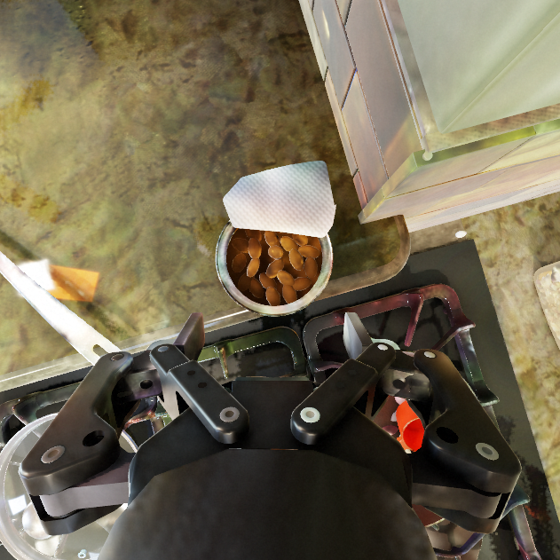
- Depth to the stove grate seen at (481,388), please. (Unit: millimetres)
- approx. 402 mm
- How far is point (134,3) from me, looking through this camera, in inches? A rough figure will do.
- approx. 11 in
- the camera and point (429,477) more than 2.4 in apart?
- yes
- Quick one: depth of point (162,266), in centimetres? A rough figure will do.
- approx. 27 cm
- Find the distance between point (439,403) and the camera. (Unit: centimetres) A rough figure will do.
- approx. 11 cm
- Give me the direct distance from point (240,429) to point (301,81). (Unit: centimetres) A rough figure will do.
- approx. 31 cm
